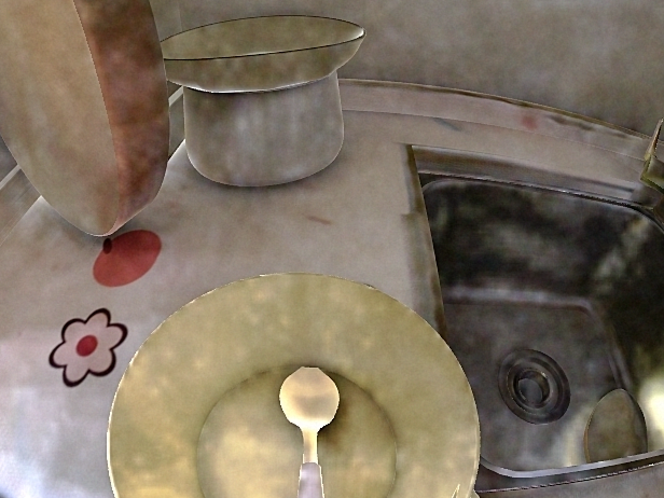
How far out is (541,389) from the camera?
445mm

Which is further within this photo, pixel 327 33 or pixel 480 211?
pixel 480 211

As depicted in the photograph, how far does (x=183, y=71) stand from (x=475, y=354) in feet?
1.493

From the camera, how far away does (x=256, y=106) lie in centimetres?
29.8

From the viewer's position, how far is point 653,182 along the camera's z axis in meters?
0.391

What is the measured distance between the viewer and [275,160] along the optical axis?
0.329 meters

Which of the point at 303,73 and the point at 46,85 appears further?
the point at 303,73

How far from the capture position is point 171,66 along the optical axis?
26.1cm

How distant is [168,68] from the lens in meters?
0.268

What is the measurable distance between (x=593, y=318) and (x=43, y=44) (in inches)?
27.99

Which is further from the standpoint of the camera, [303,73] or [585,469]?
[303,73]

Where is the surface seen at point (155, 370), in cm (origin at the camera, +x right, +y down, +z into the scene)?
(-8.3, 5.6, 16.1)

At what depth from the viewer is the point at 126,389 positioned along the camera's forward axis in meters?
0.143

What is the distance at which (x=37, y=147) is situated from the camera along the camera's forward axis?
0.247 meters

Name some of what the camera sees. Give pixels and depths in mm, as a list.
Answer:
- thick brown disc (82, 69): 151 mm
- grey pot (286, 139): 322 mm

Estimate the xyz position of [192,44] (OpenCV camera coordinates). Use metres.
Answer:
(-0.148, -0.226, 0.361)

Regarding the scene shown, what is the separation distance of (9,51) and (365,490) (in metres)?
0.360

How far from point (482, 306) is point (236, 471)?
1.464ft
